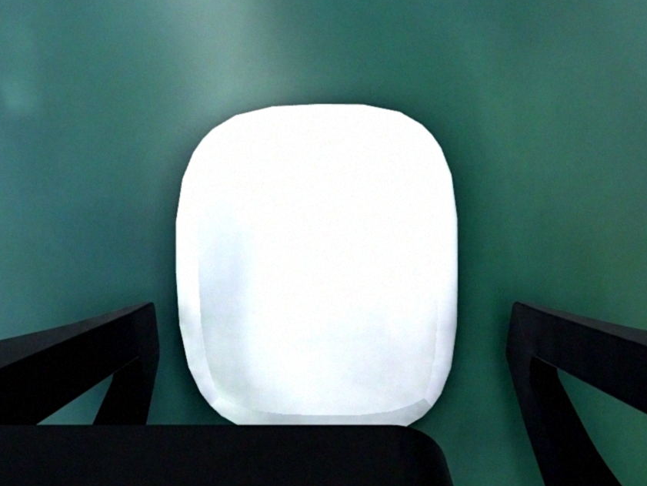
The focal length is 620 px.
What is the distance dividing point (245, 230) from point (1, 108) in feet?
0.245

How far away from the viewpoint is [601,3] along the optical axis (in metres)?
0.159

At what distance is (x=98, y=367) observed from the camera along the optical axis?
103 millimetres

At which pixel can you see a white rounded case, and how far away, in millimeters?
(346, 303), 138 millimeters

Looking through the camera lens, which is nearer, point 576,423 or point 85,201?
point 576,423

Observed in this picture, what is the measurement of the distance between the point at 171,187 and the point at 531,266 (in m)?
0.095

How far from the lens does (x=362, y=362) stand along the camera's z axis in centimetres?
14.0

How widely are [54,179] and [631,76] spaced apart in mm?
150

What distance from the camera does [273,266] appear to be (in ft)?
0.449

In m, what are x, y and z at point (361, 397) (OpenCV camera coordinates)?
(0.009, 0.036, 0.142)

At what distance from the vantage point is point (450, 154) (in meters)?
0.160

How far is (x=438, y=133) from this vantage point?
0.523 ft

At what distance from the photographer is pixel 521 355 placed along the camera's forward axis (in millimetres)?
134

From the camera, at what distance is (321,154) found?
137 mm

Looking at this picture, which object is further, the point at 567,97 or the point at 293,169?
the point at 567,97

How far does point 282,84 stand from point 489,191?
0.196 ft

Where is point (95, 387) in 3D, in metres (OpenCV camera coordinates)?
(-0.060, 0.038, 0.160)
